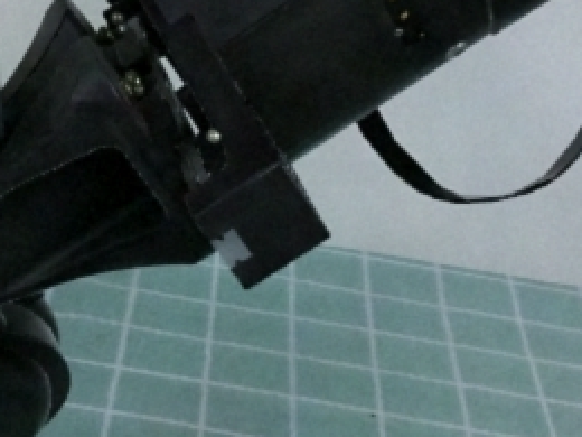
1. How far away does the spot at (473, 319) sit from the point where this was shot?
735 millimeters
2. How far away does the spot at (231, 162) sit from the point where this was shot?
217 millimeters
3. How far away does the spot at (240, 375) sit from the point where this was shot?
633 millimeters
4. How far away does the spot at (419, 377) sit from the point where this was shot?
669 millimeters
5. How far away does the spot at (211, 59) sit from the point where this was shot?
233 millimeters
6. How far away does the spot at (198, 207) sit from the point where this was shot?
211 millimeters
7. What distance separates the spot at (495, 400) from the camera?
665 millimeters
